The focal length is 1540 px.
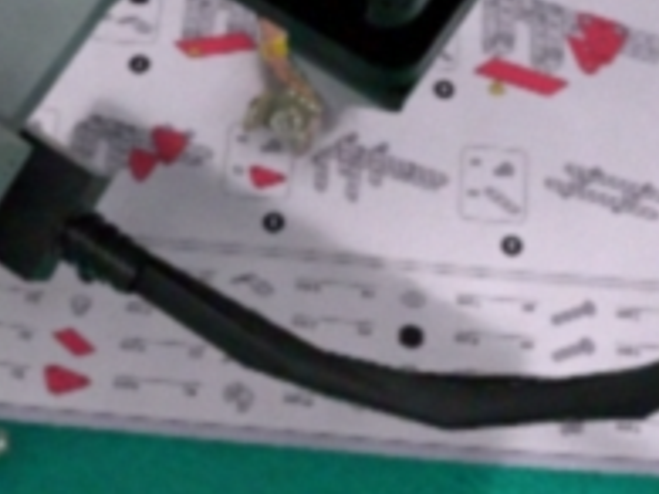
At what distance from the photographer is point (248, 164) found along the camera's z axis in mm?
355

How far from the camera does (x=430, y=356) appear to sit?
34.0 cm

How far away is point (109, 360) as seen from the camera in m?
0.335

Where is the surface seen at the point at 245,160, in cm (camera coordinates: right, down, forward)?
(-1.9, -2.0, 35.5)

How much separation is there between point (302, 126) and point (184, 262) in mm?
41

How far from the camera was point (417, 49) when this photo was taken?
0.716 ft

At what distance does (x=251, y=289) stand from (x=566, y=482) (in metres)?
0.080

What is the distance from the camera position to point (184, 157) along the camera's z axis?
1.166 ft

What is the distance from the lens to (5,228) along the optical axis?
0.652 feet

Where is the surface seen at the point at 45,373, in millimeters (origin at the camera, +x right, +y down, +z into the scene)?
(-59, 26, 333)

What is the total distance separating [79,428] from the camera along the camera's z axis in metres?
0.333

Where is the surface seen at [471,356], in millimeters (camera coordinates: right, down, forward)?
(31, 24, 341)

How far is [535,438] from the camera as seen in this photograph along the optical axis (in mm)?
334

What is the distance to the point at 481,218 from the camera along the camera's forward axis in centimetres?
35.3
